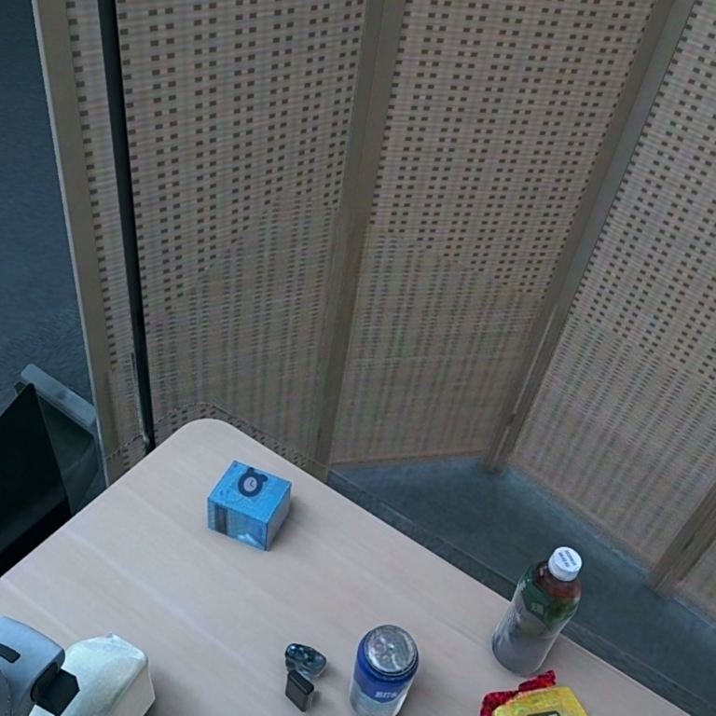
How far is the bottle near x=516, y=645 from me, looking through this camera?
About 87.1cm.
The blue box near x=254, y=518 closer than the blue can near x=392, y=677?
No.
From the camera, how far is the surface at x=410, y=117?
About 129.9cm.
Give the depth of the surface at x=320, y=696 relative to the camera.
About 86.1cm.
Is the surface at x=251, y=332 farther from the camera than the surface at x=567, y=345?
No.
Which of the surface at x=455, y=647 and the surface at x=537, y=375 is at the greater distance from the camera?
The surface at x=537, y=375.
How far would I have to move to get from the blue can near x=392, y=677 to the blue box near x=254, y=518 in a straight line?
About 27.2cm.
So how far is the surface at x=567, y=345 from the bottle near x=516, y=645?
About 94.8cm.
